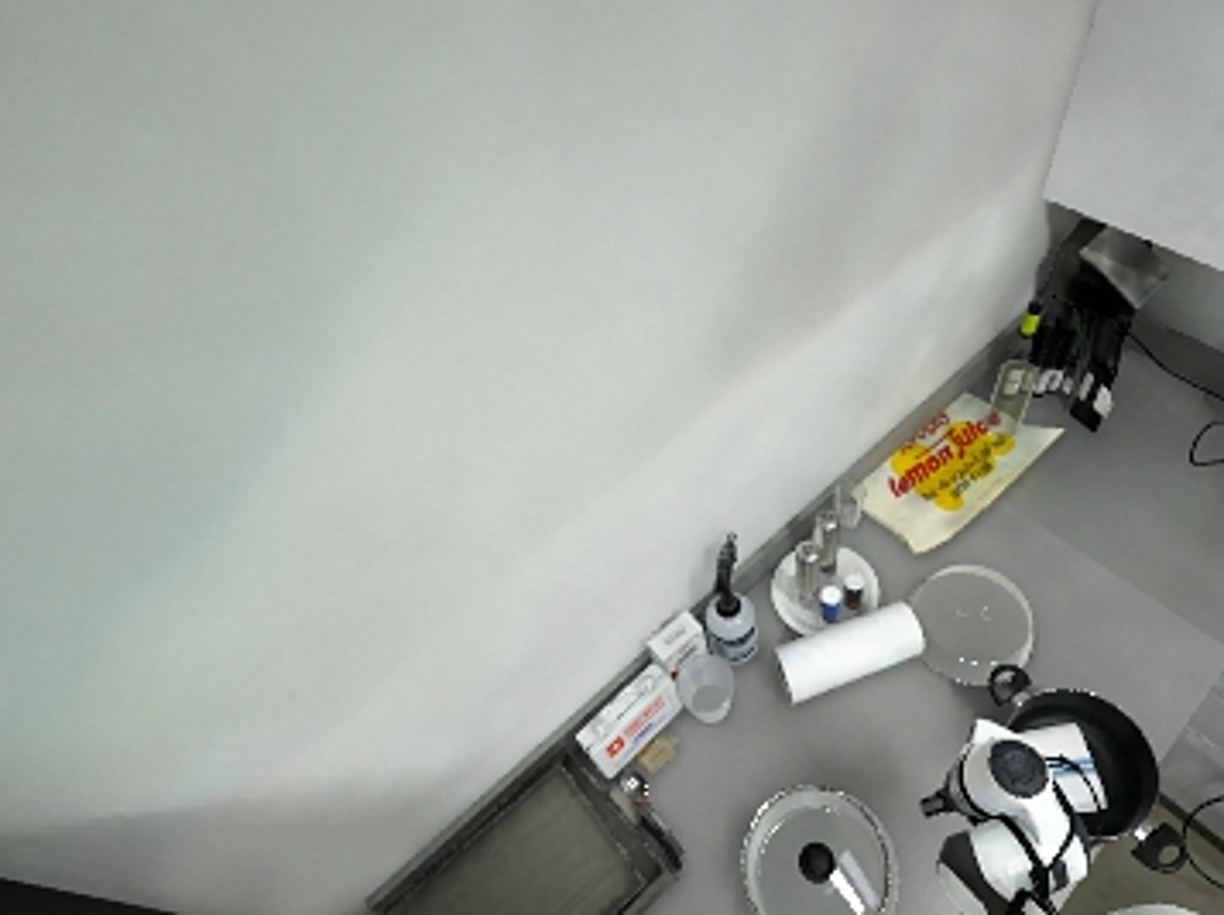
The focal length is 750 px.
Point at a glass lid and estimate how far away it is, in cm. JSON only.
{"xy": [821, 875], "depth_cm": 119.5}
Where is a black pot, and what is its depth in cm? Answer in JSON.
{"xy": [1129, 786], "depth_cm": 131.3}
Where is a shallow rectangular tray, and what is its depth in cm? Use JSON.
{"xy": [526, 913], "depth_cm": 125.2}
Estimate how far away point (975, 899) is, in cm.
86.0
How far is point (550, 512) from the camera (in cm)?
101.6
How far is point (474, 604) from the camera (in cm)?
101.3
